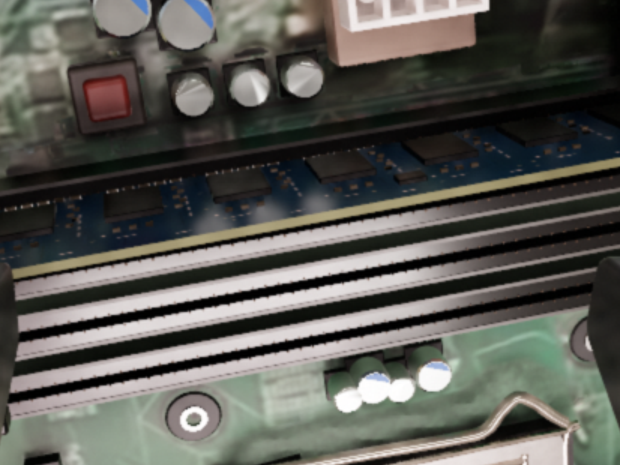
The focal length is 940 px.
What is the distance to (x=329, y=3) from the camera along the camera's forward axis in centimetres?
14.0

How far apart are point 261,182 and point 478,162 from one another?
0.031 m

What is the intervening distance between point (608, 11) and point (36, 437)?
0.394 ft

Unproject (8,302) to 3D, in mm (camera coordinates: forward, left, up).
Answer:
(100, 33, -8)

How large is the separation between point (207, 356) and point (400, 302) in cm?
3.3

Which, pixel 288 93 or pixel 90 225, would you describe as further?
pixel 288 93

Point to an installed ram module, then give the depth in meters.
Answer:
(590, 146), 0.134 meters

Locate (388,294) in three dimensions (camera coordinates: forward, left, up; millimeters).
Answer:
(161, -13, -11)

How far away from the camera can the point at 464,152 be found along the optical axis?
0.135 meters

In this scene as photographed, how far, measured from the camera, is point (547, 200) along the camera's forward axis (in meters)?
0.155

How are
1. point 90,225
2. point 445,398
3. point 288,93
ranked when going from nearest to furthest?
point 90,225 < point 288,93 < point 445,398

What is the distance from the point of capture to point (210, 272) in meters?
0.153

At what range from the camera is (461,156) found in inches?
5.32

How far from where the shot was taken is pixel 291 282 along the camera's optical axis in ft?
0.511

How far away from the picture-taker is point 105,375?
0.154m

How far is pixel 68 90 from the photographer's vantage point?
0.469 ft

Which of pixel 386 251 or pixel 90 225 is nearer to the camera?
pixel 90 225

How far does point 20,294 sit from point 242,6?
0.184ft
